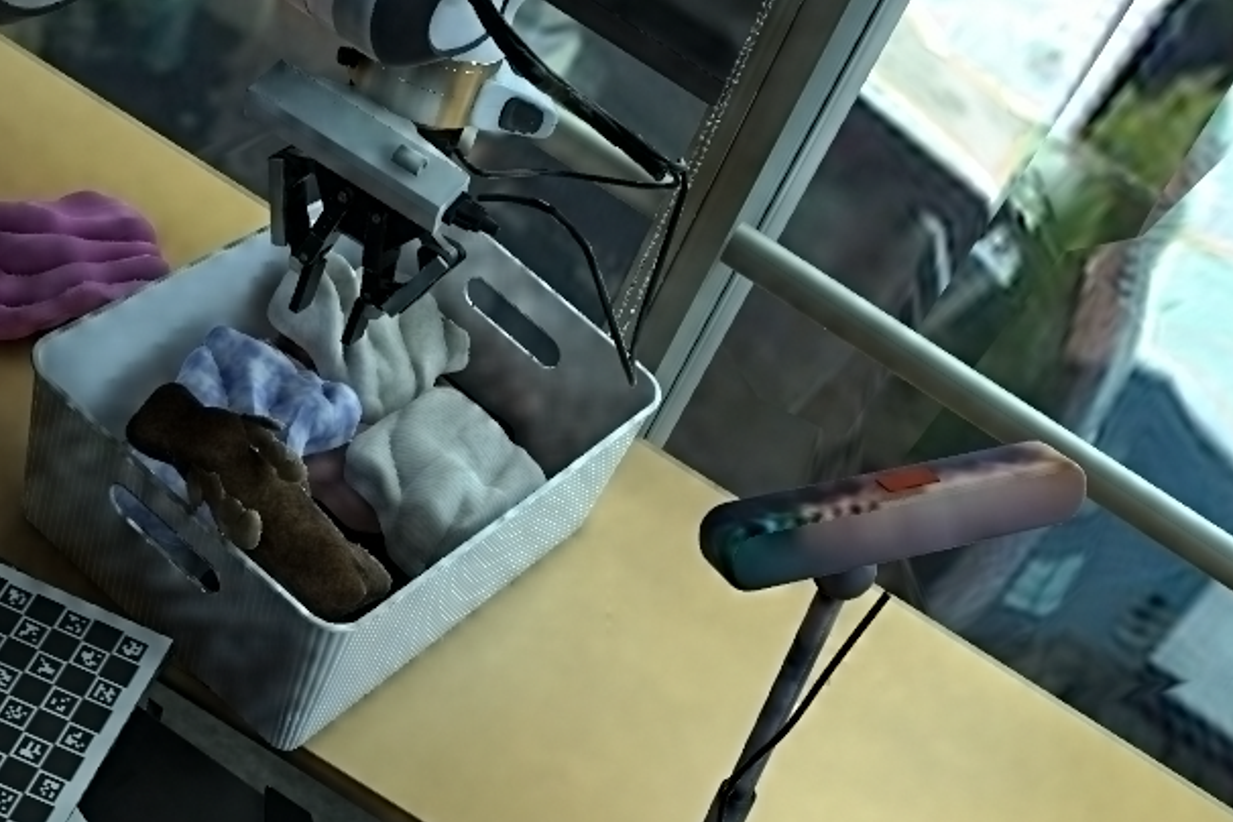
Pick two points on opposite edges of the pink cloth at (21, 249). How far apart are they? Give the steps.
Physical span ~ 10.5 cm
Edge pixels: (13, 201), (36, 331)
Apparent span = sqrt((36 - 13)**2 + (331 - 201)**2) = 132 px
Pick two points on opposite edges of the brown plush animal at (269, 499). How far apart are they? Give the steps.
Physical span ~ 19.0 cm
Edge pixels: (160, 386), (369, 602)
Apparent span = sqrt((369 - 160)**2 + (602 - 386)**2) = 301 px
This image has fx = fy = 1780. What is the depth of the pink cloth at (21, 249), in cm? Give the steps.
Distance from the camera = focal length * physical span / apparent span = 1780 * 10.5 / 132 = 141.6 cm
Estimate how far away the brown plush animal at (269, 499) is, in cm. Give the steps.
Distance from the camera = focal length * physical span / apparent span = 1780 * 19.0 / 301 = 112.4 cm
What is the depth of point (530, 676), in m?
1.36
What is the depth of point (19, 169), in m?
1.46
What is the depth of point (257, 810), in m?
1.19
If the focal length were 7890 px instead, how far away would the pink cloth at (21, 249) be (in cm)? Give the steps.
Distance from the camera = focal length * physical span / apparent span = 7890 * 10.5 / 132 = 627.6 cm
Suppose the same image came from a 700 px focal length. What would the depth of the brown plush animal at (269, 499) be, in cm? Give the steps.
Distance from the camera = focal length * physical span / apparent span = 700 * 19.0 / 301 = 44.2 cm
